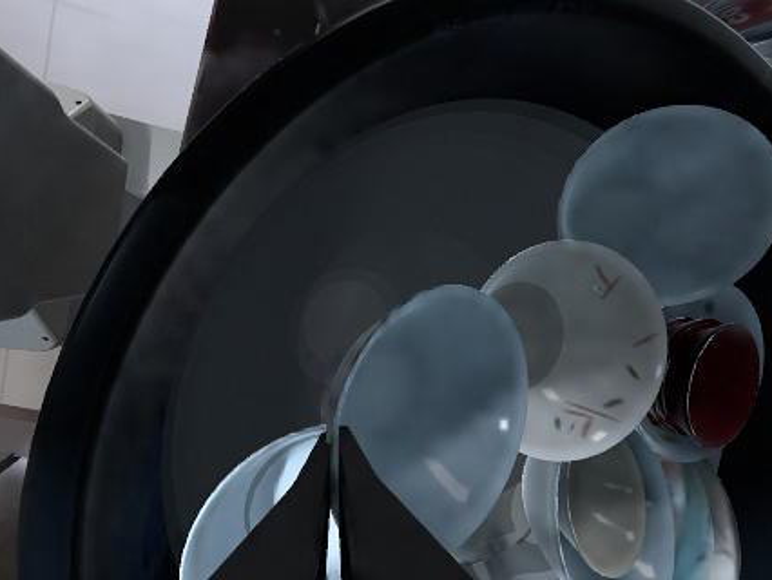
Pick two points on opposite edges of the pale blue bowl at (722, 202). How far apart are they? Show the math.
Real size ≈ 13.9 cm
Edge pixels: (593, 141), (764, 253)
Size in the image = √((764 - 593)² + (253 - 141)²) = 204 px
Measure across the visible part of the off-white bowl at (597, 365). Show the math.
Real size ≈ 14.8 cm
Edge pixels: (557, 241), (607, 449)
Size in the image = √((607 - 557)² + (449 - 241)²) = 214 px
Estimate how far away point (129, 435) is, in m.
0.147
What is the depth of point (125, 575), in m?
0.152
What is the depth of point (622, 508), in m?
0.256
